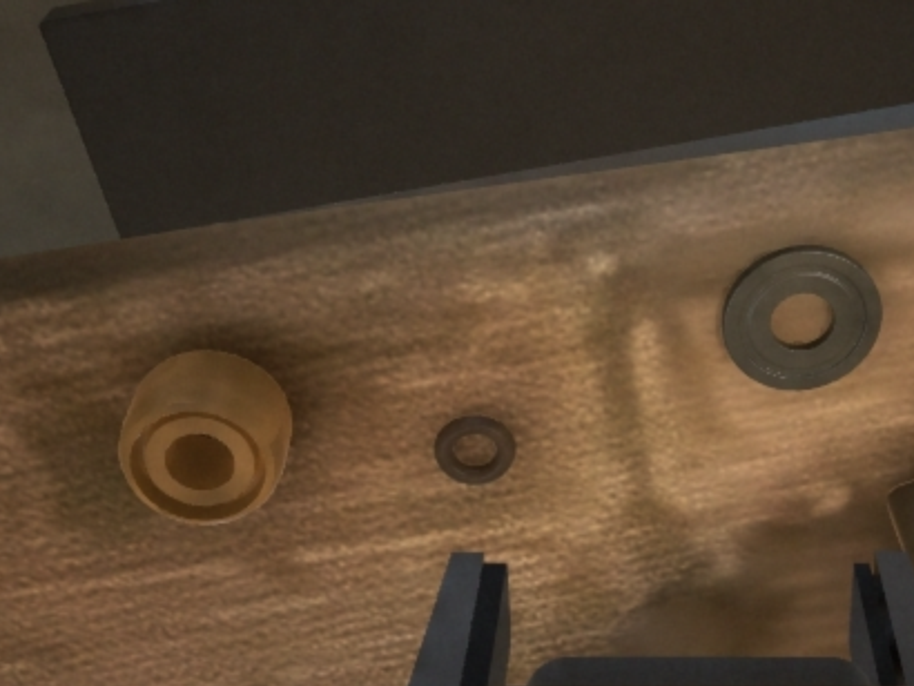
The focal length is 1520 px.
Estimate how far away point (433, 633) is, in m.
0.17
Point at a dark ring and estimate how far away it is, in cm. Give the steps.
Location: (502, 444)
Endpoints: (435, 449), (516, 449)
Span in the image = 516 - 435 = 81 px
Actual span ≈ 1.4 cm
Depth = focal length · actual span / span in the image = 1520 · 1.4 / 81 = 26.3 cm
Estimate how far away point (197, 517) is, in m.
0.26
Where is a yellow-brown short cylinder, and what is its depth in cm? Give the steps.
Location: (230, 397)
Endpoints: (184, 520), (227, 352)
Span in the image = √((227 - 184)² + (520 - 352)²) = 173 px
Actual span ≈ 2.9 cm
Depth = focal length · actual span / span in the image = 1520 · 2.9 / 173 = 25.5 cm
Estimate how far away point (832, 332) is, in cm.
26.5
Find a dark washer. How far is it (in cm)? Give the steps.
Location: (810, 263)
Endpoints: (729, 353), (873, 281)
Span in the image = √((873 - 729)² + (353 - 281)²) = 161 px
Actual span ≈ 2.8 cm
Depth = focal length · actual span / span in the image = 1520 · 2.8 / 161 = 26.4 cm
